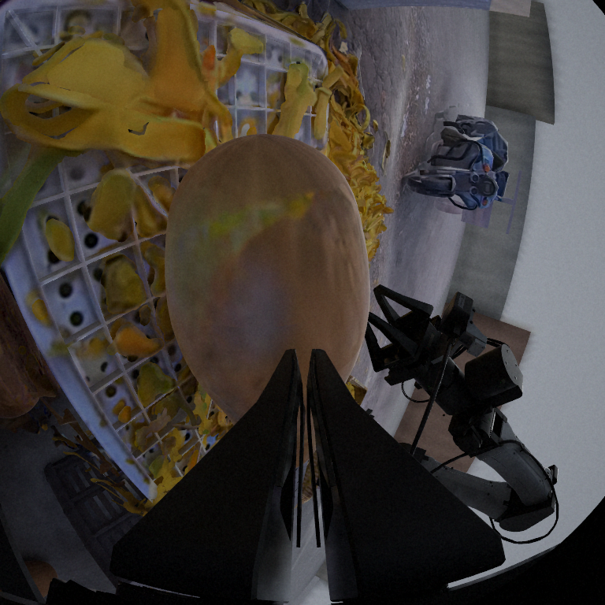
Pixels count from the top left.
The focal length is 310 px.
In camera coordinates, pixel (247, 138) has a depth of 133 mm.
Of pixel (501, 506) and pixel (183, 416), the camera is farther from pixel (501, 506).
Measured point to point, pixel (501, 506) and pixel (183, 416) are 543 mm apart.
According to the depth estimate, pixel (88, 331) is 159 mm from the camera.
